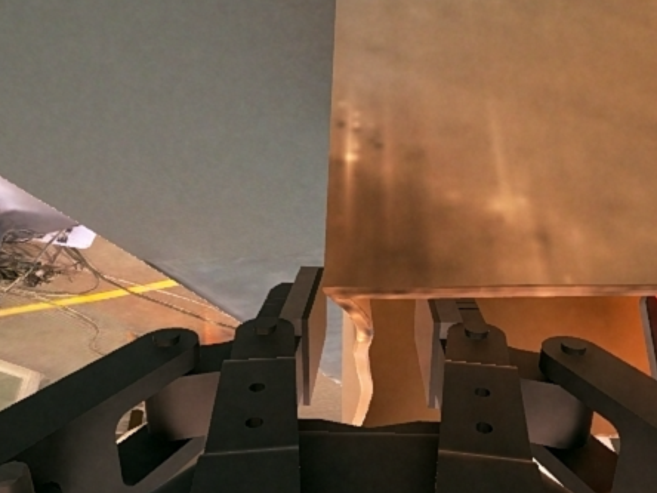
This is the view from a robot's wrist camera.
Query: closer one? the surface at (438, 119) / the surface at (622, 407)
a. the surface at (438, 119) b. the surface at (622, 407)
Result: b. the surface at (622, 407)
Query: How much distance separates the camera from the surface at (136, 250)?
a. 582 mm b. 815 mm c. 415 mm
Result: c. 415 mm
Query: Could you estimate how far the surface at (497, 276) is from the camera?
a. 54 mm b. 192 mm c. 360 mm d. 102 mm
Result: d. 102 mm
Query: Tell me the distance from the camera to the surface at (521, 178).
a. 67 mm b. 40 mm c. 113 mm
Result: c. 113 mm
Query: What's the depth of the surface at (188, 15) in this frame?
a. 240 mm b. 481 mm c. 965 mm d. 120 mm
Result: a. 240 mm
